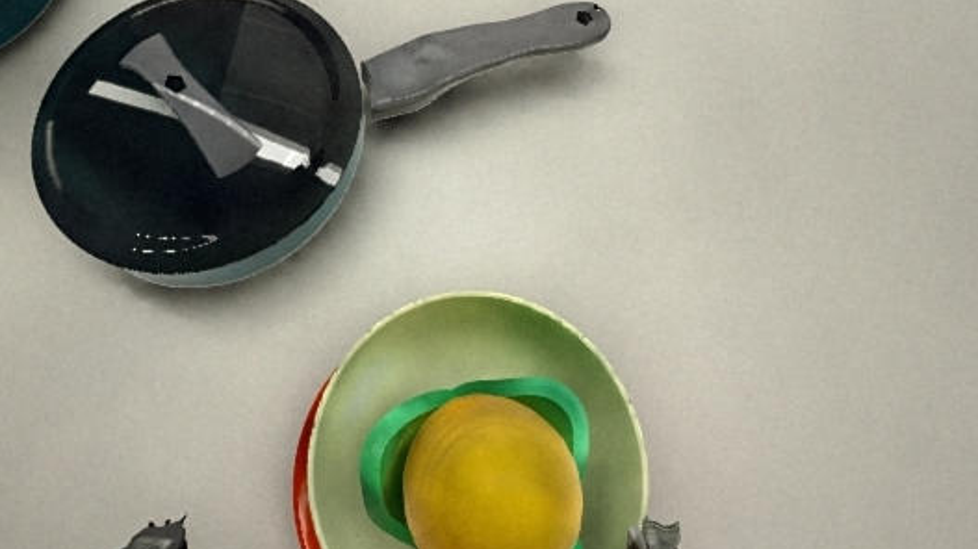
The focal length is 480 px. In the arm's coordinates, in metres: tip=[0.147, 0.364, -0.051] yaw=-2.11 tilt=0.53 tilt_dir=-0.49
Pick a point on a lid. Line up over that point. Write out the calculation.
Lid: at (173, 117)
Spot straight below the gripper: (411, 529)
Gap right in the image ≈ -0.081 m
Gap up in the image ≈ 0.111 m
Image right, in the arm's axes = (cos(yaw), sin(yaw)) = (cos(-2.11), sin(-2.11)) = (-0.513, -0.858)
Image up, in the arm's axes = (-sin(yaw), cos(yaw)) = (0.858, -0.513)
Move = gap right × image right + gap up × image up = -0.081 × (-0.513, -0.858) + 0.111 × (0.858, -0.513) = (0.137, 0.013) m
Goal = tip + move = (0.147, 0.364) + (0.137, 0.013) = (0.284, 0.377) m
Length of the move = √(0.137² + 0.013²) = 0.138 m
Lined up before the move (within 0.02 m)? 0.138 ≥ 0.02, so no
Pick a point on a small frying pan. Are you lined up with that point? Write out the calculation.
Small frying pan: at (414, 73)
Spot straight below the gripper: (411, 529)
Gap right in the image ≈ -0.004 m
Gap up in the image ≈ 0.137 m
Image right, in the arm's axes = (cos(yaw), sin(yaw)) = (cos(-2.11), sin(-2.11)) = (-0.513, -0.858)
Image up, in the arm's axes = (-sin(yaw), cos(yaw)) = (0.858, -0.513)
Move = gap right × image right + gap up × image up = -0.004 × (-0.513, -0.858) + 0.137 × (0.858, -0.513) = (0.120, -0.067) m
Goal = tip + move = (0.147, 0.364) + (0.120, -0.067) = (0.267, 0.297) m
Length of the move = √(0.120² + (-0.067)²) = 0.137 m
Lined up (within 0.02 m)? 0.137 ≥ 0.02, so no
